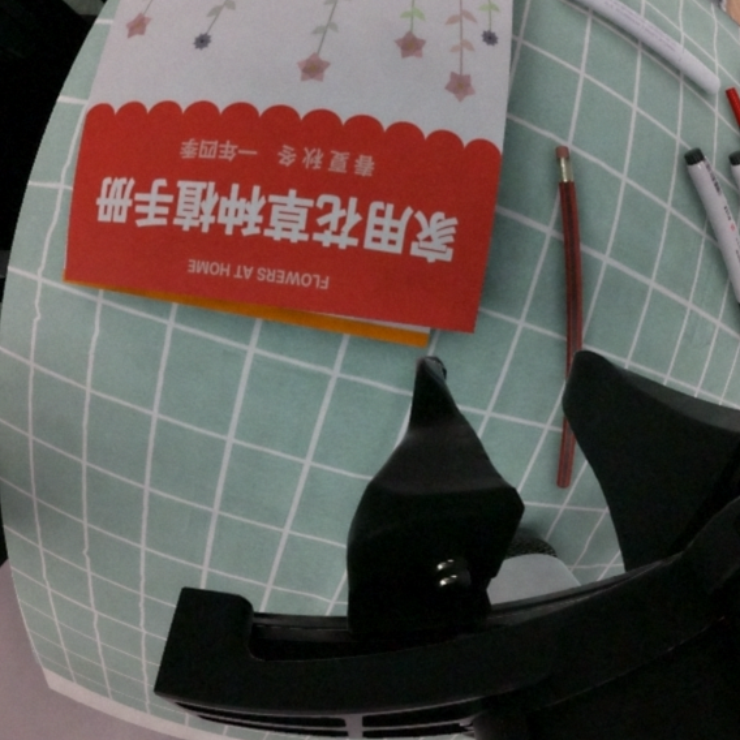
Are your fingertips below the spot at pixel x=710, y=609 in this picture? No.
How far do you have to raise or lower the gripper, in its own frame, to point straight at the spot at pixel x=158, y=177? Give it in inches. In the tool frame, the vertical correction needed to align with the spot at pixel x=158, y=177 is 2.2 in up.
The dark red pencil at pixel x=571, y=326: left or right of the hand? Should be right.
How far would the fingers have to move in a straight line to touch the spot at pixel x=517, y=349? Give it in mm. It's 76 mm.
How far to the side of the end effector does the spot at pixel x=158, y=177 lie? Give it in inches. Around 4.7 in to the left.
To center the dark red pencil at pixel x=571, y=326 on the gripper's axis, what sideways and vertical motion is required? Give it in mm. To center the dark red pencil at pixel x=571, y=326 on the tool axis, the gripper moves 61 mm to the right and 14 mm down.
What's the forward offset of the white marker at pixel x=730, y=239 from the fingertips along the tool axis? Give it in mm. 76 mm along the approach axis.
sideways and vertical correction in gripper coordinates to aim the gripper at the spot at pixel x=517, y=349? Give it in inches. Aligning the claw with the spot at pixel x=517, y=349 in the gripper's own frame takes 1.3 in to the right and 1.1 in down.
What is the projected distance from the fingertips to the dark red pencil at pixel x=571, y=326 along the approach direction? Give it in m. I'd say 0.062 m.
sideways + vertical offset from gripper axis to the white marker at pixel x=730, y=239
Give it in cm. Aligning the claw with the white marker at pixel x=730, y=239 in the tool frame takes 18.7 cm to the right and 3.9 cm up.
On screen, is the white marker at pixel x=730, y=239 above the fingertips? Yes.
